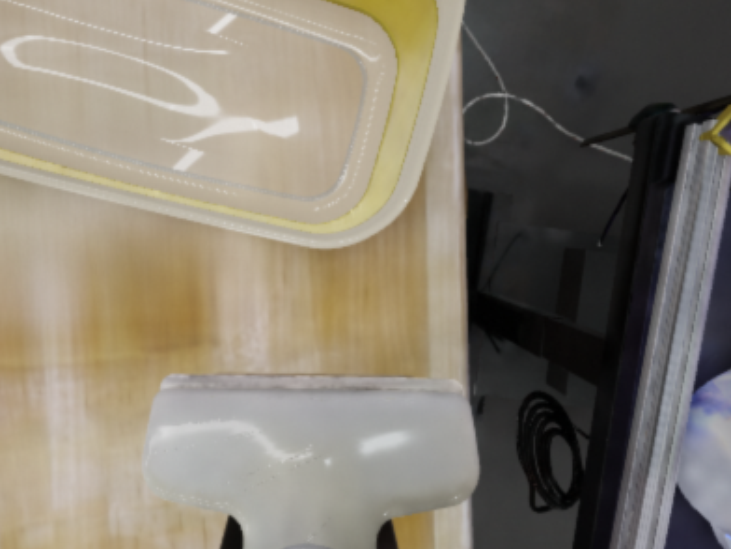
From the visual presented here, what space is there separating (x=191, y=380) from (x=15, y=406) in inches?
5.40

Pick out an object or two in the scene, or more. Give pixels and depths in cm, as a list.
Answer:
- white bag clip (258, 439): 11.2 cm

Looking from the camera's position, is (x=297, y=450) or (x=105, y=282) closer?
(x=297, y=450)

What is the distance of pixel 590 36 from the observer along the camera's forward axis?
48.49 inches

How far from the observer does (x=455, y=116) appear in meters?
0.206

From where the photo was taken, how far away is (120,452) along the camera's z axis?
20.0 centimetres

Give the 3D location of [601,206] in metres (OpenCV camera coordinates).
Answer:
(0.651, -0.204, 1.292)

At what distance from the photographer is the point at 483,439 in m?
1.311

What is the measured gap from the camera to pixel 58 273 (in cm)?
18.4

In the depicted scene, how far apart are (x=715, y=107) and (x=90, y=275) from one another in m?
0.536

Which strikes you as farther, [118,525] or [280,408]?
[118,525]

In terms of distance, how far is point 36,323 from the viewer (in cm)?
18.6

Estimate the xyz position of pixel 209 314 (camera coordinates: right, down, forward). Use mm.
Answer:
(-76, 18, 199)

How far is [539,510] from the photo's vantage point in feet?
2.642

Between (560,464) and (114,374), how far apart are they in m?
1.418

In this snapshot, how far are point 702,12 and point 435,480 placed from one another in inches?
66.55

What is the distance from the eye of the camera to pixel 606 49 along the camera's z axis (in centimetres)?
124.4

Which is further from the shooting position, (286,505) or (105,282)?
(105,282)
